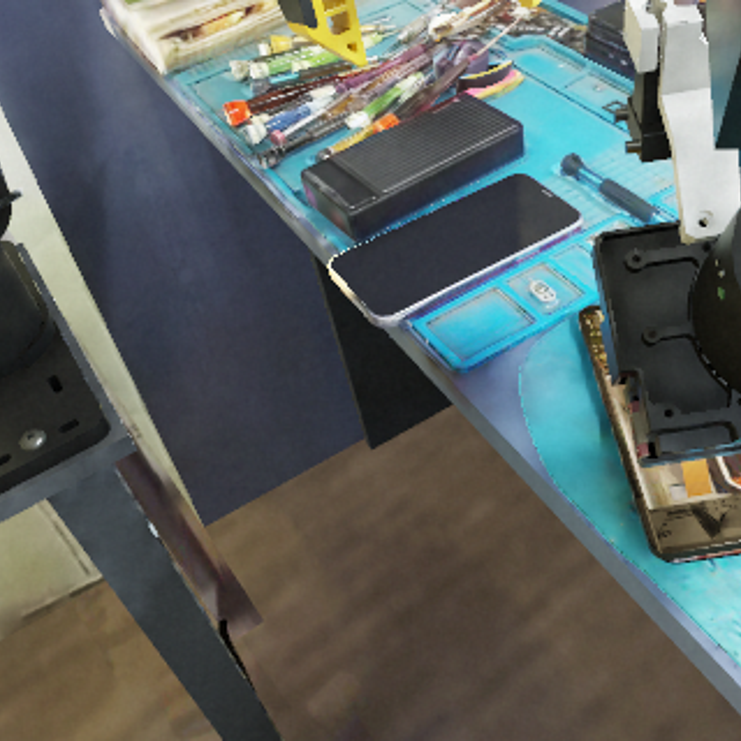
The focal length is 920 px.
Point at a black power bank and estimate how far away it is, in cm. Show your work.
Pixel: (364, 209)
Edges: (319, 212), (511, 116)
Span in the image = sqrt((511 - 319)**2 + (212 - 116)**2) = 215 px
True span ~ 13.8 cm
Distance = focal length * true span / span in the image = 920 * 13.8 / 215 = 59.1 cm
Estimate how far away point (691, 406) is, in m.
0.255
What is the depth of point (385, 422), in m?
1.403
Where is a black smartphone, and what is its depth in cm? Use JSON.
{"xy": [369, 279], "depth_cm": 52.0}
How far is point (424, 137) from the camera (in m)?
0.585
